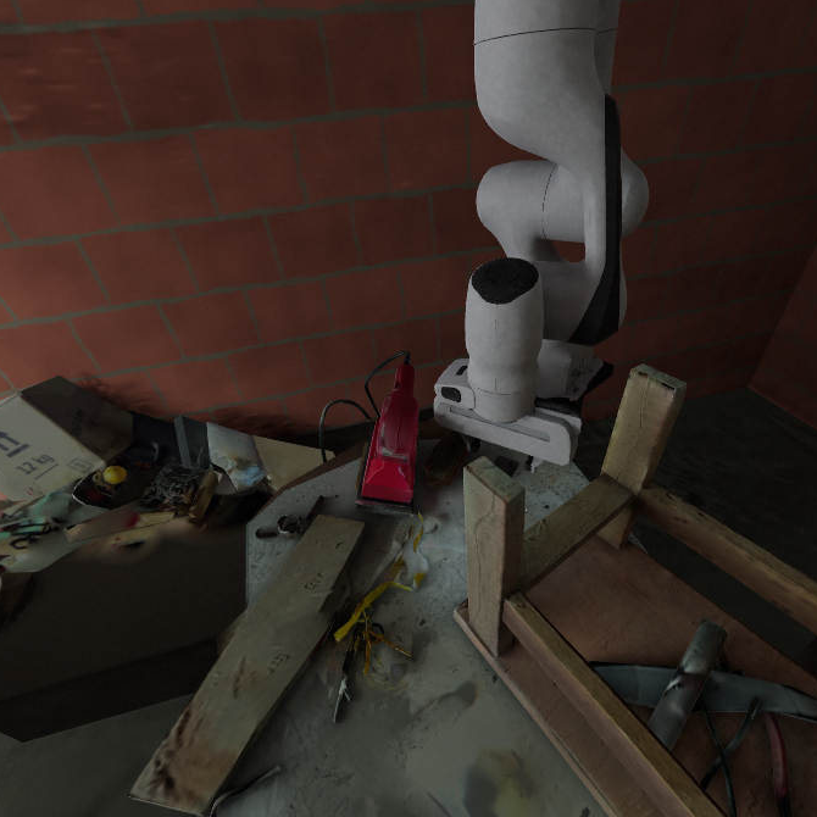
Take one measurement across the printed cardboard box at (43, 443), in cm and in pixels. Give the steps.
Actual span ≈ 30.1 cm
Endpoints: (19, 391), (63, 485)
Apparent span = √((63 − 19)² + (485 − 391)²) = 104 px
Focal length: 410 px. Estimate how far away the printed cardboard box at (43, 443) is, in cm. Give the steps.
Depth = focal length × actual span ÷ apparent span = 410 × 30.1 ÷ 104 = 118.7 cm
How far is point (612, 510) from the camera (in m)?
0.45
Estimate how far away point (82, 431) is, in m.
1.28
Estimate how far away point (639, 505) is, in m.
0.47
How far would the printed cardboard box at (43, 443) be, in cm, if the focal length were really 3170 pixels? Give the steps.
Depth = focal length × actual span ÷ apparent span = 3170 × 30.1 ÷ 104 = 917.5 cm
